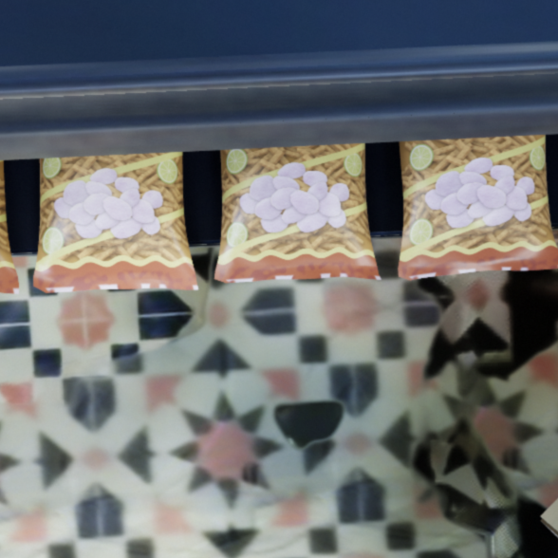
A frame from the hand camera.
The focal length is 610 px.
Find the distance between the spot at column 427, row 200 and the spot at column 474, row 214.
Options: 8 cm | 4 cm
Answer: 4 cm
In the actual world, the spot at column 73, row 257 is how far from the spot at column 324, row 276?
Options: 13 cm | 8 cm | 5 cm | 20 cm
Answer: 20 cm
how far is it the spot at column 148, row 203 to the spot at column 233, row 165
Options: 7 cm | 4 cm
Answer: 7 cm
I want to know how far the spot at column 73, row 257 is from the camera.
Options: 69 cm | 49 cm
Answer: 49 cm
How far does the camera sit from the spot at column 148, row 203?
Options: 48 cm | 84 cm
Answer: 48 cm
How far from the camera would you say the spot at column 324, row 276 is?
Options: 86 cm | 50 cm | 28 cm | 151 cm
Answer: 50 cm
